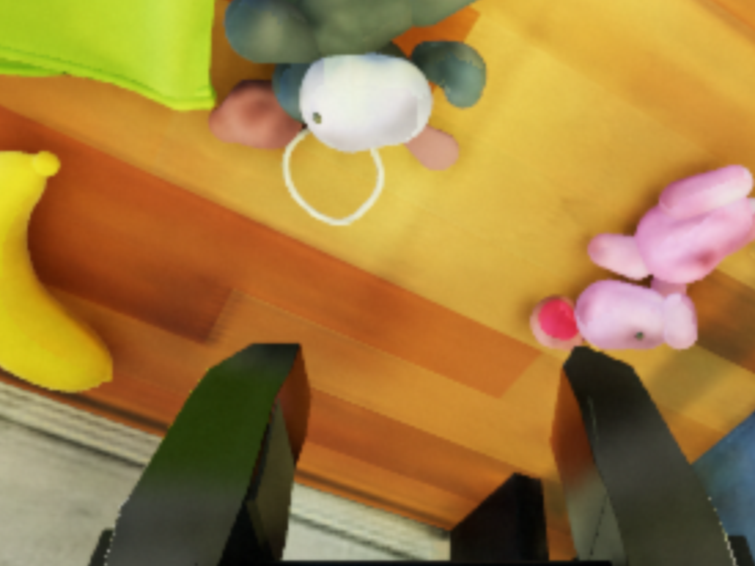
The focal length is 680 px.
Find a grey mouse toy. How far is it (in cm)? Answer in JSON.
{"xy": [333, 64], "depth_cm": 15.2}
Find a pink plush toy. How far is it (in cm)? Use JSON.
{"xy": [687, 243], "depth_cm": 18.9}
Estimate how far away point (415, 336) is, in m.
0.24
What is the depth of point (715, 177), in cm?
18.5
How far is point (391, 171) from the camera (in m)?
0.20
